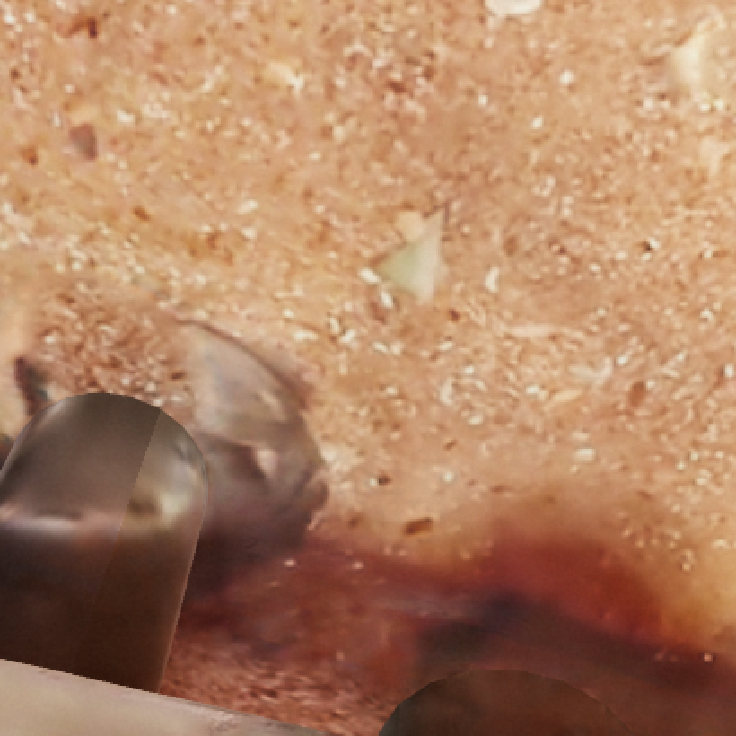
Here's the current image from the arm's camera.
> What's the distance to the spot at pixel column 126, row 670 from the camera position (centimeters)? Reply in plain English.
Looking through the camera, the spot at pixel column 126, row 670 is about 49.7 cm away.
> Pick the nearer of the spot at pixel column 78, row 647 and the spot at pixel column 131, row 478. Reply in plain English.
The nearer to the camera, of the spot at pixel column 78, row 647 and the spot at pixel column 131, row 478, is the spot at pixel column 78, row 647.
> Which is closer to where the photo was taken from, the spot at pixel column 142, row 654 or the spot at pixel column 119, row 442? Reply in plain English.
Out of the spot at pixel column 142, row 654 and the spot at pixel column 119, row 442, closest to the camera is the spot at pixel column 142, row 654.
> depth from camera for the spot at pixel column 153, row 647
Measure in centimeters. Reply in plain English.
The image puts the spot at pixel column 153, row 647 at a depth of 52.4 cm.
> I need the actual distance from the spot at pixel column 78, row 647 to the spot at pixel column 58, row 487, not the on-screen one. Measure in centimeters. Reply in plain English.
The distance separating the spot at pixel column 78, row 647 and the spot at pixel column 58, row 487 is roughly 9.4 cm.
